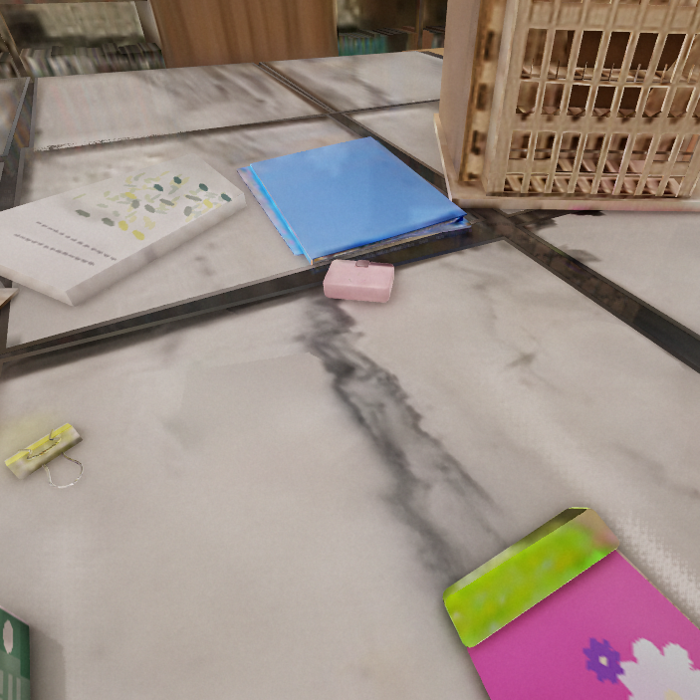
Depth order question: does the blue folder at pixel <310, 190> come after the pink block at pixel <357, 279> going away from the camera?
yes
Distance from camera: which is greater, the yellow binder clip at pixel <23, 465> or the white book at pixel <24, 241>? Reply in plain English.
The white book is further.
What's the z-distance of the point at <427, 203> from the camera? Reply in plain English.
Roughly 0.590 meters.
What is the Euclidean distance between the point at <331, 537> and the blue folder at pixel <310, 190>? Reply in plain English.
It comes to 0.498 meters.
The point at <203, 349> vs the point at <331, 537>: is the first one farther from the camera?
yes
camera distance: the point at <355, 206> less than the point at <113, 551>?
no
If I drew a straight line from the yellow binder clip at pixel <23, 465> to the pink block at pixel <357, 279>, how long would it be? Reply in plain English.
About 0.297 meters apart.
